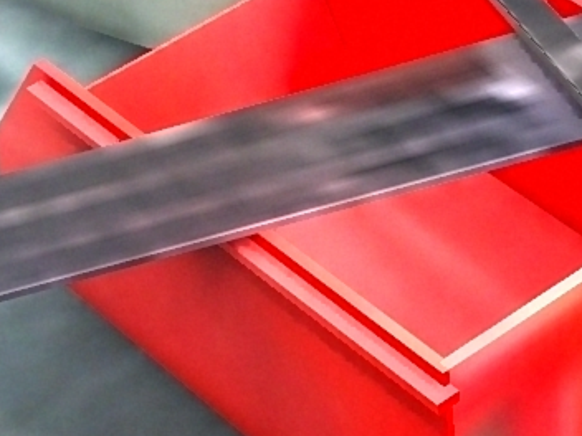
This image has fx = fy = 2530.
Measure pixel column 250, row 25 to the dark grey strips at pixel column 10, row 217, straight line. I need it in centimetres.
Close to 15.0 centimeters.
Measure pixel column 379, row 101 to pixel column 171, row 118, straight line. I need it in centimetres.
Close to 11.5 centimeters.
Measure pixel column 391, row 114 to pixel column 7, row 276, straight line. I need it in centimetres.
Close to 9.7 centimeters.
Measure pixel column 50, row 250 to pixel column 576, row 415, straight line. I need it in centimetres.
Close to 12.2 centimeters.
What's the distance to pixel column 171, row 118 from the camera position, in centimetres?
Estimated at 69.0 centimeters.
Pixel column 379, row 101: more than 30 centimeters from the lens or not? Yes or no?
Yes.
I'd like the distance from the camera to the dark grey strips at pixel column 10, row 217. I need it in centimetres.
That's 57.0 centimeters.
